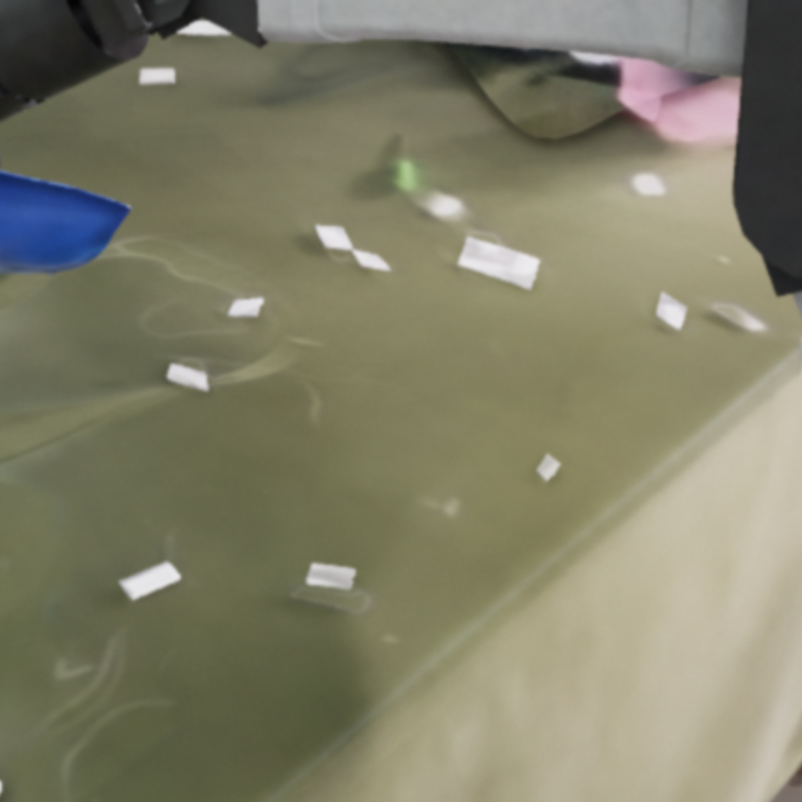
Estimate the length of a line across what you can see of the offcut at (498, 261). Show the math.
True size ≈ 5.2 cm
Edges: (463, 250), (535, 274)
Apparent size = sqrt((535 - 463)^2 + (274 - 250)^2) = 76 px
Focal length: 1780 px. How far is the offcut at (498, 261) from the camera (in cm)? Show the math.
Depth = focal length * true size / apparent size = 1780 * 5.2 / 76 = 121.8 cm
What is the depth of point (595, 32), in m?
0.621
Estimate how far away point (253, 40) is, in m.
0.665
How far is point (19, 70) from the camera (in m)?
0.722
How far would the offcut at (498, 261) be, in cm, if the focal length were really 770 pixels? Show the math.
Depth = focal length * true size / apparent size = 770 * 5.2 / 76 = 52.7 cm
